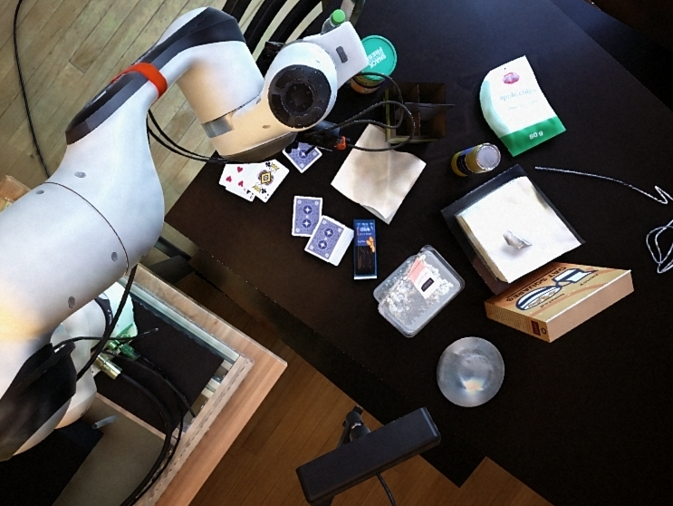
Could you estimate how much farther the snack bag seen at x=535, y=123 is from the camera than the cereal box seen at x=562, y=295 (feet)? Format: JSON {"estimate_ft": 0.5}
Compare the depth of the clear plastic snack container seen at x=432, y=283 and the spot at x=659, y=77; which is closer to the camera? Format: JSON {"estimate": "clear plastic snack container seen at x=432, y=283"}
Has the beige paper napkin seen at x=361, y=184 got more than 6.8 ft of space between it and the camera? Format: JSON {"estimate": false}
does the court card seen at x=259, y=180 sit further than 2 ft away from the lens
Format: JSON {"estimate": true}
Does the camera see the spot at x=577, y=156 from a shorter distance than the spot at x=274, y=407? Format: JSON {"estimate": true}
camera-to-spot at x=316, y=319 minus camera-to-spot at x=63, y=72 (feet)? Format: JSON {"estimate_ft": -1.9}
